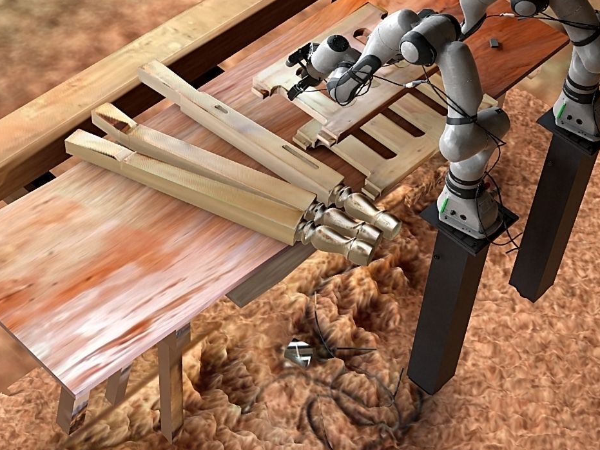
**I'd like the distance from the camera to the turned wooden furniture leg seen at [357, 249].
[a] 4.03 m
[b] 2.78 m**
[a] 4.03 m

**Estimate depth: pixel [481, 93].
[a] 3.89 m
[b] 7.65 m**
[a] 3.89 m

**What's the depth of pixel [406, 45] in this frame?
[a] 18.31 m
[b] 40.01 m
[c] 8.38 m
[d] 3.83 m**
[d] 3.83 m

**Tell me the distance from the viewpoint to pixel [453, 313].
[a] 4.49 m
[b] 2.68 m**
[a] 4.49 m

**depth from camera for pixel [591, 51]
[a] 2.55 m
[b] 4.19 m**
[b] 4.19 m

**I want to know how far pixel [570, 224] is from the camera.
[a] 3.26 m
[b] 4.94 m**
[b] 4.94 m

